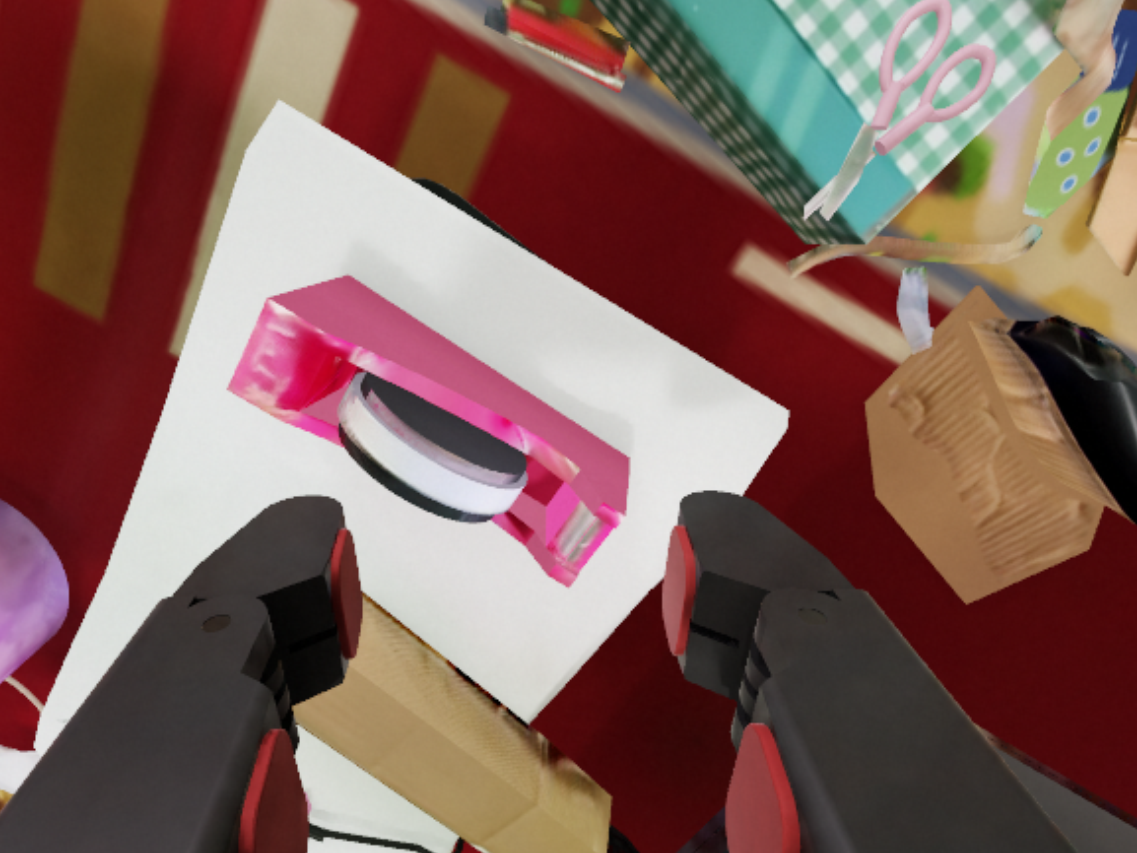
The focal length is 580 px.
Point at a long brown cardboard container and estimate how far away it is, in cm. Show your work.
Pixel: (475, 739)
Edges: (424, 813), (500, 703)
Size in pixels = sqrt((500 - 424)^2 + (813 - 703)^2) = 134 px
Real size ≈ 8.2 cm
Depth = focal length * real size / size in pixels = 580 * 8.2 / 134 = 35.5 cm
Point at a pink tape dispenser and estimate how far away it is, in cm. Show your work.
Pixel: (300, 357)
Edges: (260, 315), (610, 533)
Size in pixels = sqrt((610 - 260)^2 + (533 - 315)^2) = 412 px
Real size ≈ 16.8 cm
Depth = focal length * real size / size in pixels = 580 * 16.8 / 412 = 23.7 cm
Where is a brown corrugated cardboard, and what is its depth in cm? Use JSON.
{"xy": [1031, 523], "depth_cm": 53.8}
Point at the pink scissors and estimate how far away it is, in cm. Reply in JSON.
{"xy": [933, 2], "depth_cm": 31.6}
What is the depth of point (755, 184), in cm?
45.1
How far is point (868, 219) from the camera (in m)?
0.36
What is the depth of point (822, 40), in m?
0.33
